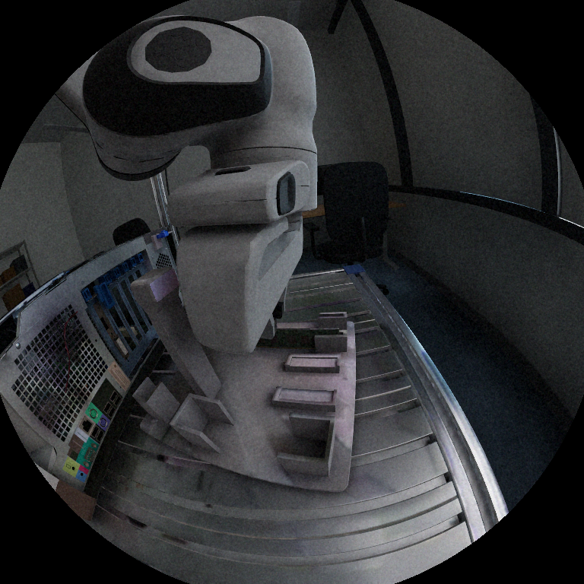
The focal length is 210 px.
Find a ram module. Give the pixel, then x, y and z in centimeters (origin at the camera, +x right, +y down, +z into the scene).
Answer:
(284, 338), at (-0.9, 5.5, 24.7)

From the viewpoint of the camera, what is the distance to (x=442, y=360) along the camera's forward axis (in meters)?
1.020

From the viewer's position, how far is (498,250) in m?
0.877

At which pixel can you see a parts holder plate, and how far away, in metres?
(277, 427), 0.160 metres

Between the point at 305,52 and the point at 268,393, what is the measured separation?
0.305 m

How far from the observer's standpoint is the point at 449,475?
8.9 centimetres

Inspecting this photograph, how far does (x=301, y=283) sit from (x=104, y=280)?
0.341 metres

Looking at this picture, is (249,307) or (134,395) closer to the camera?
(249,307)

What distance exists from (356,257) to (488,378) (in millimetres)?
1209

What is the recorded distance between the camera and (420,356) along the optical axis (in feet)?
0.679

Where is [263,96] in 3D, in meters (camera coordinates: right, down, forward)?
(-0.016, -0.110, 0.084)

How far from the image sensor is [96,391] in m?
0.143

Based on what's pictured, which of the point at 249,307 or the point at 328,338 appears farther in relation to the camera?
the point at 328,338

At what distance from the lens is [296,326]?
0.291 m

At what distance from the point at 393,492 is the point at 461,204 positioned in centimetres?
174.8

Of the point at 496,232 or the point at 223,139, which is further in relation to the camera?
the point at 496,232

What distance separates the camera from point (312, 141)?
0.132 meters

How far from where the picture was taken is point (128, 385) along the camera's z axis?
194 millimetres

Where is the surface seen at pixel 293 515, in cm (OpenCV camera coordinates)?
(0.1, 16.8, 9.7)
